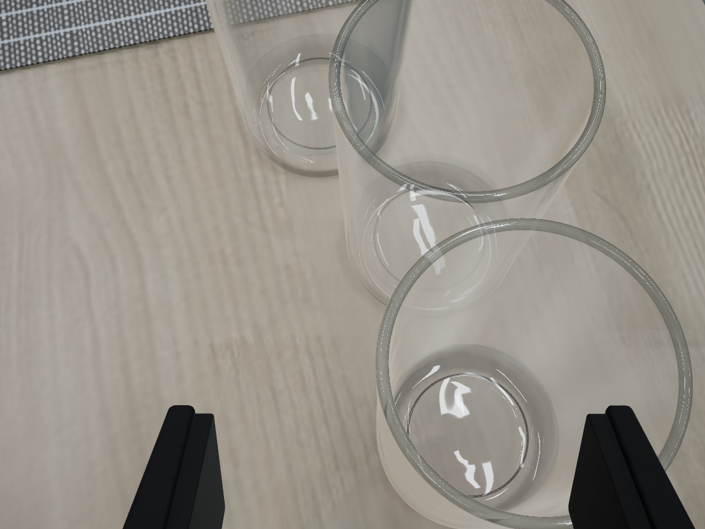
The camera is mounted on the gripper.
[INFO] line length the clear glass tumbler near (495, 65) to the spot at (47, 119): 17.6 cm
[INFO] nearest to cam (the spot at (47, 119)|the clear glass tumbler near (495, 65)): the clear glass tumbler near (495, 65)
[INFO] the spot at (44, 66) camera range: 31.3 cm
